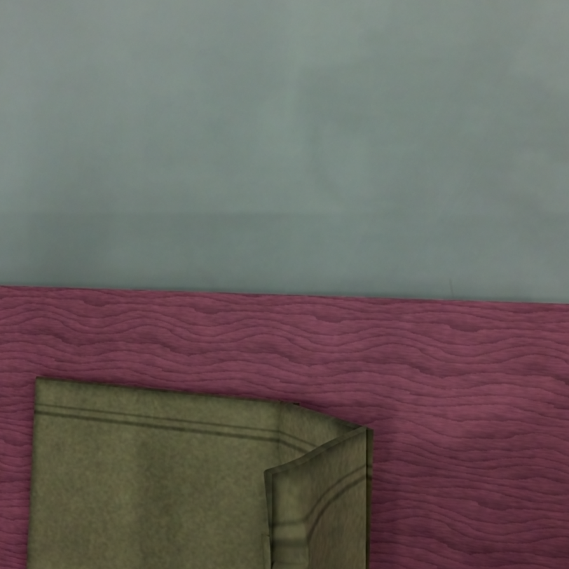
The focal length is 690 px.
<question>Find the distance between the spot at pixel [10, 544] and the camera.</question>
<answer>The depth is 38.5 centimeters.</answer>
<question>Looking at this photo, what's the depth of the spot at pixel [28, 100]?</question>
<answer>Its depth is about 48.0 centimeters.</answer>
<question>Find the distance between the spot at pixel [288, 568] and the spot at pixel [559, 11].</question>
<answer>32.7 centimeters or so.</answer>
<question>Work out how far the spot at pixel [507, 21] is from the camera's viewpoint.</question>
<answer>The depth is 38.3 centimeters.</answer>
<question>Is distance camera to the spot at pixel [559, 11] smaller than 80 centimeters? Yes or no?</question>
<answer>yes</answer>
